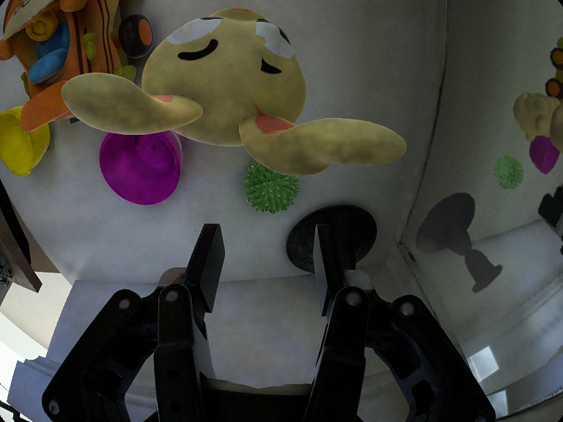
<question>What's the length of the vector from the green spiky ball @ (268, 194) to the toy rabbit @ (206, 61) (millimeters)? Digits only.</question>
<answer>109</answer>
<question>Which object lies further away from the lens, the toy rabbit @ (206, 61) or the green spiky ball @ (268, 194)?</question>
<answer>green spiky ball</answer>
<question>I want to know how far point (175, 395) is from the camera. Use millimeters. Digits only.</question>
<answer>42</answer>
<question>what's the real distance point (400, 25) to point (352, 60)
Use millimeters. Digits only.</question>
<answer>49</answer>
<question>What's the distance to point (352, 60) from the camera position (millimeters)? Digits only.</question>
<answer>136</answer>
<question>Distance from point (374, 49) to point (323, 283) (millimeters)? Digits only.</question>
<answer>153</answer>
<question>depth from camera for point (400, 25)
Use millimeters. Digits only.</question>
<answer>118</answer>
